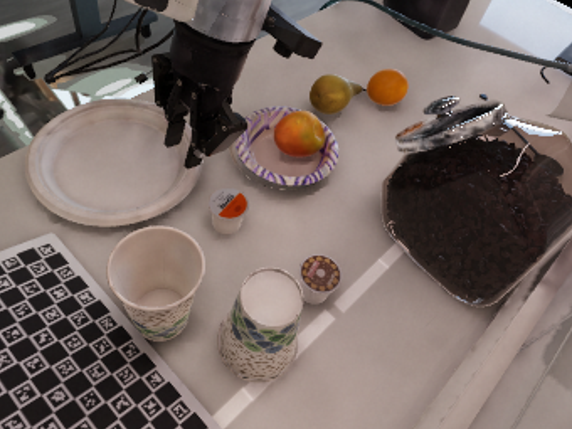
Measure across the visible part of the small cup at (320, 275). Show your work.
True size ~ 5.5 cm
Edges: (320, 254), (320, 302)
Size in pixels = 302 - 254 = 48 px
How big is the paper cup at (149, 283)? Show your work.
True size ~ 10.4 cm
Edges: (134, 325), (171, 227)
Size in pixels = sqrt((171 - 134)**2 + (325 - 227)**2) = 105 px
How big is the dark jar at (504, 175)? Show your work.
True size ~ 22.0 cm
Edges: (417, 263), (553, 127)
Size in pixels = sqrt((553 - 417)**2 + (263 - 127)**2) = 192 px
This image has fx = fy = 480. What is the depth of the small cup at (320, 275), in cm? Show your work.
Depth = focal length * true size / size in pixels = 480 * 5.5 / 48 = 55.0 cm
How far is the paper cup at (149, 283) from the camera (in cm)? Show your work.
Depth = focal length * true size / size in pixels = 480 * 10.4 / 105 = 47.5 cm
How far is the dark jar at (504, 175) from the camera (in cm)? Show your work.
Depth = focal length * true size / size in pixels = 480 * 22.0 / 192 = 55.0 cm
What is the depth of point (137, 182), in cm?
63.7
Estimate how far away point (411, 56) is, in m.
0.919
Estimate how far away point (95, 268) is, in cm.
55.7
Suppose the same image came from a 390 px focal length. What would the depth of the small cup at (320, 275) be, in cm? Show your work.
Depth = focal length * true size / size in pixels = 390 * 5.5 / 48 = 44.7 cm
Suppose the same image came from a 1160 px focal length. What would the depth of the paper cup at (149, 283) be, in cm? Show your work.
Depth = focal length * true size / size in pixels = 1160 * 10.4 / 105 = 114.9 cm
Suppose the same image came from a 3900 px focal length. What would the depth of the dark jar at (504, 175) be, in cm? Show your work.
Depth = focal length * true size / size in pixels = 3900 * 22.0 / 192 = 446.9 cm
